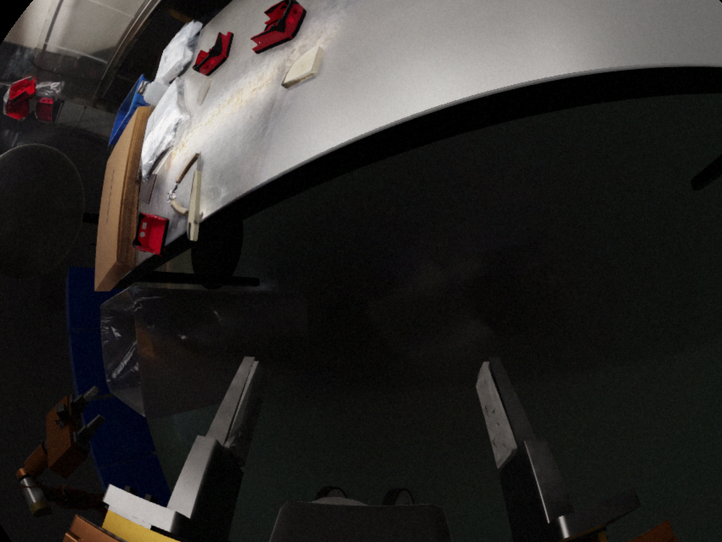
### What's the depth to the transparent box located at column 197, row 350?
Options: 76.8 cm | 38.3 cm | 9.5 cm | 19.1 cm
76.8 cm

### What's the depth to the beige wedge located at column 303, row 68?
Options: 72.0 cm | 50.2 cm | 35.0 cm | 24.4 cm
35.0 cm

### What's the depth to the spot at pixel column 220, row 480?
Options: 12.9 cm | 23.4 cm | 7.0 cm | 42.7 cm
7.0 cm

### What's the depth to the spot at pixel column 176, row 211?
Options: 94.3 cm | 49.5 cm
49.5 cm

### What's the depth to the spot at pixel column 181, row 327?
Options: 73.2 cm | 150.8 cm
73.2 cm

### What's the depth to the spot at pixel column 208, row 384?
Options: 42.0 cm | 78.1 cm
78.1 cm

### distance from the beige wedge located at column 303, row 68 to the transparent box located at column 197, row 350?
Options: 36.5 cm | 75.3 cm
75.3 cm

